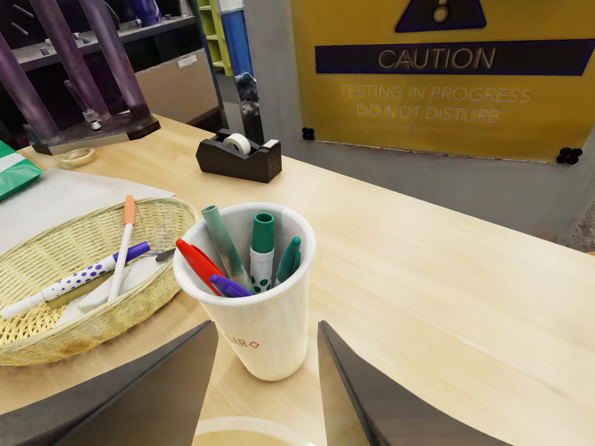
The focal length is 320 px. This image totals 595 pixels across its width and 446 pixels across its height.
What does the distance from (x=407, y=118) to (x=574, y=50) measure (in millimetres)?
438

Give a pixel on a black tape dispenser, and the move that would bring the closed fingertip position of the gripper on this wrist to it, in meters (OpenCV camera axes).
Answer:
[248,160], offset (-0.064, -0.137, 0.370)

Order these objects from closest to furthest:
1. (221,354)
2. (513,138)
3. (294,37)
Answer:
(221,354), (513,138), (294,37)

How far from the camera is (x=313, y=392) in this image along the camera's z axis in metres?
0.256

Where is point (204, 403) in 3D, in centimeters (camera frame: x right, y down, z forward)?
(-7.6, 14.7, 25.8)

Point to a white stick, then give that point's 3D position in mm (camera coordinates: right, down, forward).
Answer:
[117, 274], at (-187, 53, 328)

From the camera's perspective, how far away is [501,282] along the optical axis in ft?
1.054

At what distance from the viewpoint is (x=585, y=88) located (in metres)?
0.836

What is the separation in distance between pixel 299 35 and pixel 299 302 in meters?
1.098

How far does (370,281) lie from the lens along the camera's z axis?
33.7cm

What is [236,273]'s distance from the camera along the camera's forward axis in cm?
23.3

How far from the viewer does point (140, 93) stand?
2.331 ft

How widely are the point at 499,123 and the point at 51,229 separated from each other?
1135 mm

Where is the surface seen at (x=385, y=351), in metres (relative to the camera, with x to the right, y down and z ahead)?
(0.077, 0.113, 0.277)

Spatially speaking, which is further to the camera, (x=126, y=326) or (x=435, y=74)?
(x=435, y=74)

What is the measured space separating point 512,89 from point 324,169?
74.9 centimetres

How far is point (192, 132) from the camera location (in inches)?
27.49

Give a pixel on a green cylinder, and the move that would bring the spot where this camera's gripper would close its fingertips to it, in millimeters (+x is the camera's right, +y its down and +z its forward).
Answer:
[233, 259], offset (-35, -13, 112)

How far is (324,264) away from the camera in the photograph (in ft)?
1.188

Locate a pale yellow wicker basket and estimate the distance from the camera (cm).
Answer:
(33, 350), 25.6 cm

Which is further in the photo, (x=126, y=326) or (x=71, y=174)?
(x=71, y=174)
